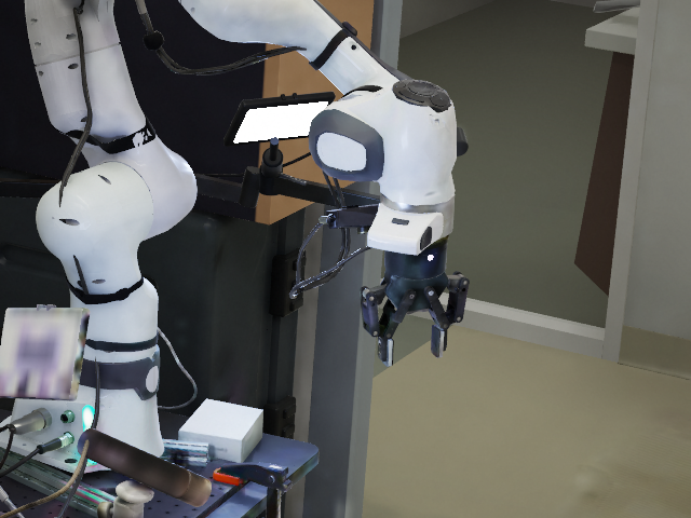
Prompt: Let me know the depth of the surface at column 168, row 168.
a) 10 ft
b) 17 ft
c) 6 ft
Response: a)

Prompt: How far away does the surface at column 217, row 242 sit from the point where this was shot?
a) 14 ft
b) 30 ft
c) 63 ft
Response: a)

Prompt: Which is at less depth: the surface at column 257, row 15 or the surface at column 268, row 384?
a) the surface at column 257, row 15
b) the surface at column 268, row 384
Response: a)

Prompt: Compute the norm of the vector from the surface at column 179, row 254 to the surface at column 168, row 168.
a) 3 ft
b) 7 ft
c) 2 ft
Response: a)

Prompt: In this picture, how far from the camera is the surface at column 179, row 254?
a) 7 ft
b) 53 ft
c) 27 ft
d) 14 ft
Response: d)

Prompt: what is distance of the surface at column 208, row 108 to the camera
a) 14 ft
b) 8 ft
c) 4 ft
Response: a)

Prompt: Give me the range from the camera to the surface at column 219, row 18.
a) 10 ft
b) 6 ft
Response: a)

